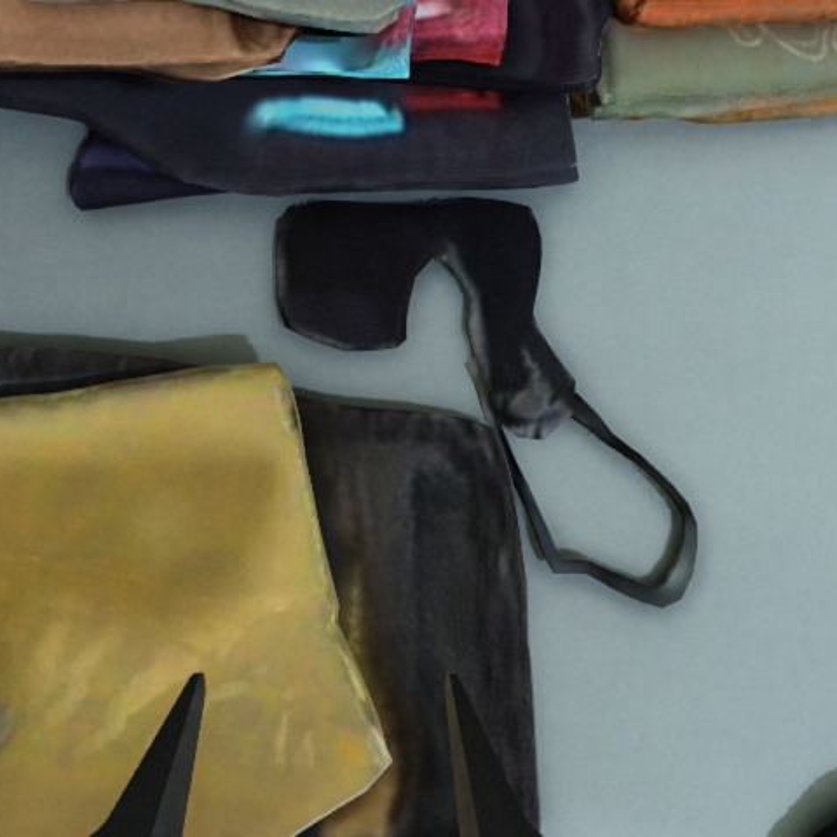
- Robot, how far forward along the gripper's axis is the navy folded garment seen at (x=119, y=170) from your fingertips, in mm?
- approx. 172 millimeters
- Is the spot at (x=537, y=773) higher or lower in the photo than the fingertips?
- lower
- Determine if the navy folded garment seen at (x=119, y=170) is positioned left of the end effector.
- yes
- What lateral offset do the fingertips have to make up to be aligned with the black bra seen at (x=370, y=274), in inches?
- right by 0.5 inches
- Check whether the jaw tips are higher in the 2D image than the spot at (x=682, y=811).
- yes
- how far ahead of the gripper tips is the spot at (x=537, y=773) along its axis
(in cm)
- approx. 3.0 centimeters
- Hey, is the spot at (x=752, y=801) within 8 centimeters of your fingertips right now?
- no
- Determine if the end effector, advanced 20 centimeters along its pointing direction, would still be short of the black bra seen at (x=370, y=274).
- no
